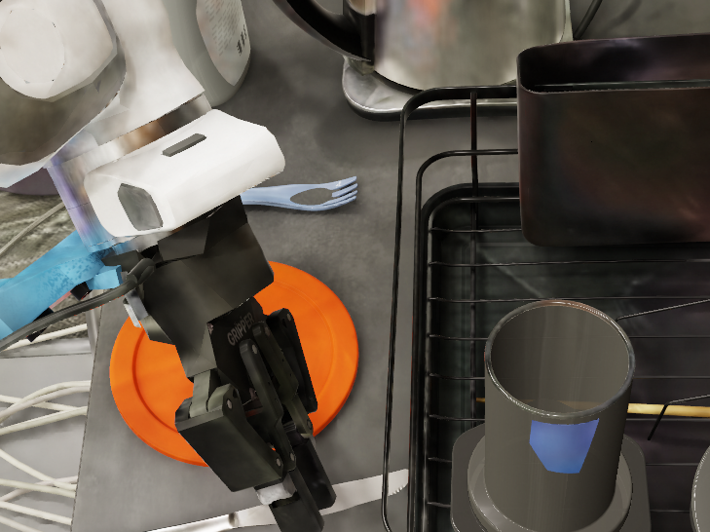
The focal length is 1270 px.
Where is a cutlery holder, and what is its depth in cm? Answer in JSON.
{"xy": [638, 170], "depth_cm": 70.4}
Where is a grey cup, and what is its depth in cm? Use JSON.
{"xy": [522, 481], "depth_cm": 59.1}
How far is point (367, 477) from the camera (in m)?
0.735
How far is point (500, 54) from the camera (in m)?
0.868
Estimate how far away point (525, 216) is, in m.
0.744
